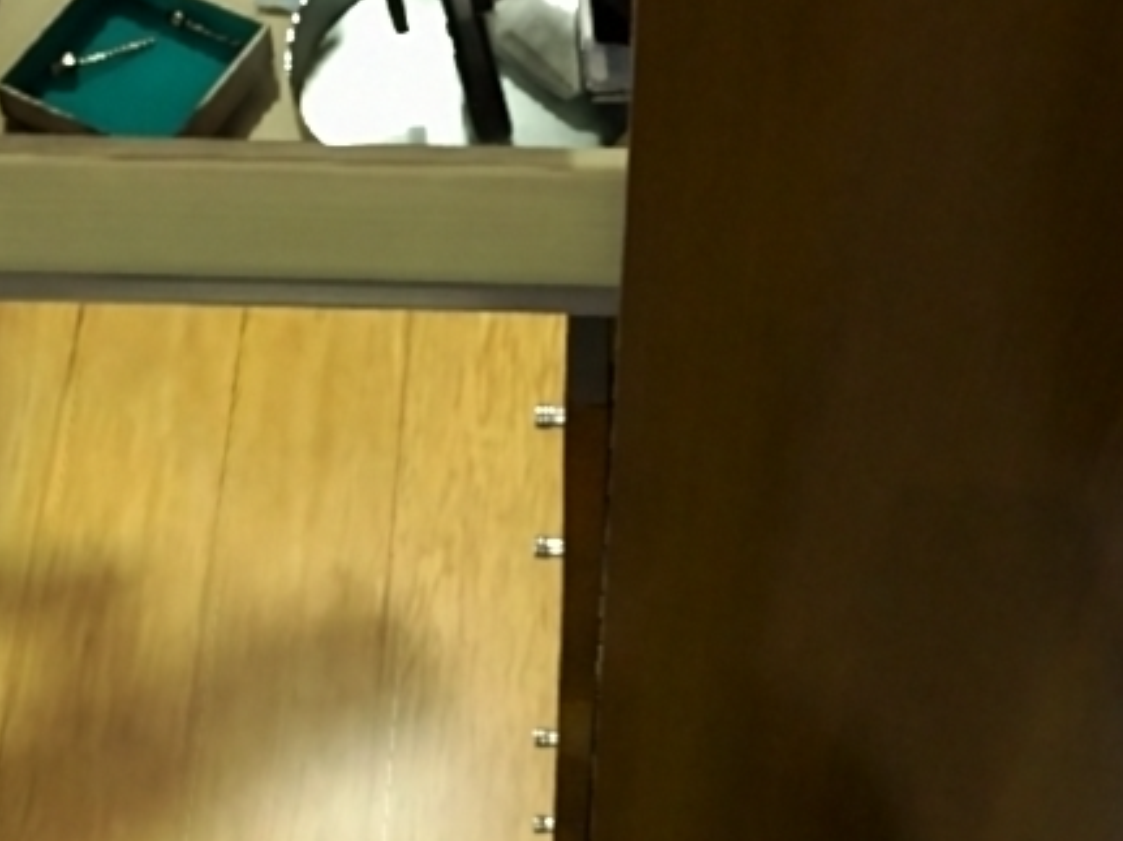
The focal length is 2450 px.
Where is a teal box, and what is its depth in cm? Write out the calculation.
Pixel: (134, 9)
Edge pixels: (40, 31), (231, 110)
Apparent size = √((231 - 40)² + (110 - 31)²) = 207 px
Actual size ≈ 7.5 cm
Distance from the camera = focal length · actual size / apparent size = 2450 · 7.5 / 207 = 88.8 cm
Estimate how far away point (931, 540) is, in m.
0.849
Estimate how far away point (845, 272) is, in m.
0.725
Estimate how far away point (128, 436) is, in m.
1.954
